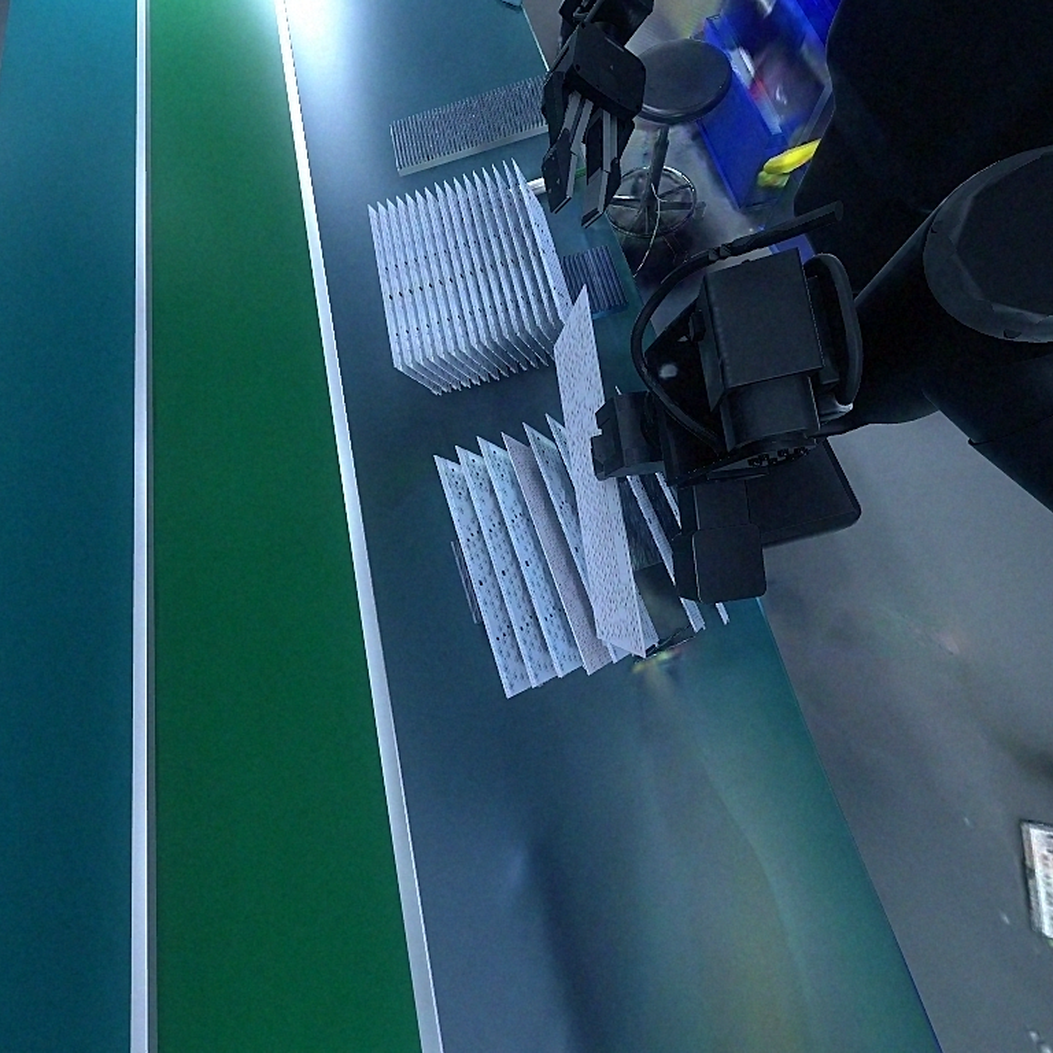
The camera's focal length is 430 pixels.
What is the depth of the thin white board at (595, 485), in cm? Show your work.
Actual size ≈ 37.3 cm
Edges: (568, 316), (621, 648)
Size in pixels = √((621 − 568)² + (648 − 316)²) = 336 px
Distance from the camera = focal length × actual size ÷ size in pixels = 430 × 37.3 ÷ 336 = 47.7 cm
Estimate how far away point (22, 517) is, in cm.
93.3
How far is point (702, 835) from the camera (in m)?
0.613
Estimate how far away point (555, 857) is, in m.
0.632
